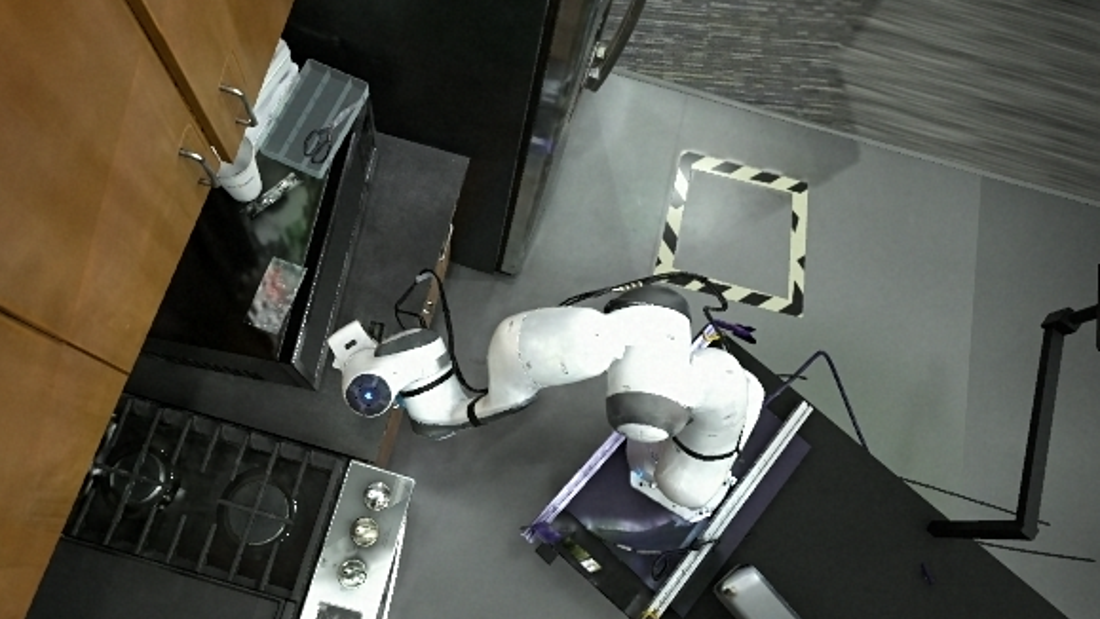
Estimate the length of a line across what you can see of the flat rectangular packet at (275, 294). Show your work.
True size ≈ 12.4 cm
Edge pixels: (260, 328), (290, 262)
Size in the image = √((290 − 260)² + (328 − 262)²) = 72 px
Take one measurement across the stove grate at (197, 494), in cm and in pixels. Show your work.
True size ≈ 43.0 cm
Edge pixels: (95, 464), (320, 530)
Size in the image = √((320 − 95)² + (530 − 464)²) = 234 px
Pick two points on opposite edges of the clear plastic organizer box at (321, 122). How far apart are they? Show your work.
True size ≈ 13.1 cm
Edge pixels: (283, 101), (345, 135)
Size in the image = √((345 − 283)² + (135 − 101)²) = 71 px
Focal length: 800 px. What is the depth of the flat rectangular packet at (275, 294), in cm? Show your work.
Depth = focal length × true size ÷ size in the image = 800 × 12.4 ÷ 72 = 137.8 cm
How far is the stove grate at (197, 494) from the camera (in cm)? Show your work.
Depth = focal length × true size ÷ size in the image = 800 × 43.0 ÷ 234 = 147.0 cm
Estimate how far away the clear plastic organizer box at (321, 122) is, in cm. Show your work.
Depth = focal length × true size ÷ size in the image = 800 × 13.1 ÷ 71 = 147.6 cm
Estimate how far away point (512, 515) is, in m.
2.383
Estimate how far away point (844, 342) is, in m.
2.629
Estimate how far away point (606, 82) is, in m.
2.891
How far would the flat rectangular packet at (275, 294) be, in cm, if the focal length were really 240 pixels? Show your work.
Depth = focal length × true size ÷ size in the image = 240 × 12.4 ÷ 72 = 41.3 cm
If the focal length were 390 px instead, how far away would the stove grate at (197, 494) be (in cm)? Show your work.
Depth = focal length × true size ÷ size in the image = 390 × 43.0 ÷ 234 = 71.7 cm
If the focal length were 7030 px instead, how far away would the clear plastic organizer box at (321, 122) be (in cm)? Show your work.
Depth = focal length × true size ÷ size in the image = 7030 × 13.1 ÷ 71 = 1297.1 cm
